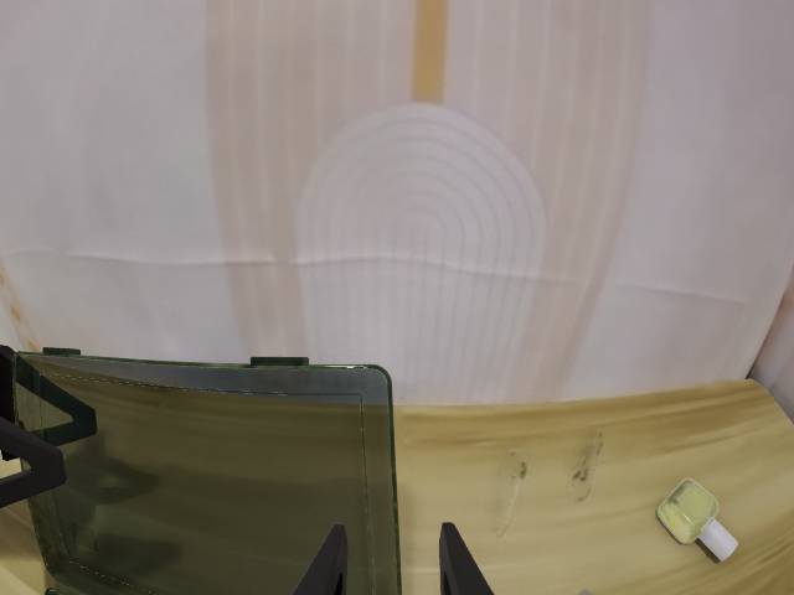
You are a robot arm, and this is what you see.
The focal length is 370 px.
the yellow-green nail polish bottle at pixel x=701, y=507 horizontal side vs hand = right
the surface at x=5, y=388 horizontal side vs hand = left
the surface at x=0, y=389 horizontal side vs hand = left
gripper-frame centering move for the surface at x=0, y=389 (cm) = 22.0 to the left, 1.4 up
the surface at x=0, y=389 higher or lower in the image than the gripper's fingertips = higher
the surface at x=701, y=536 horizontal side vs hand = right
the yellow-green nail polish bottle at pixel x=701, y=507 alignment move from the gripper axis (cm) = 19.3 to the right, 7.3 down
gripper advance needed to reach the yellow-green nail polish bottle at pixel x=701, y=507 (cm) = 2.4
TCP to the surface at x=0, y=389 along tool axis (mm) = 24
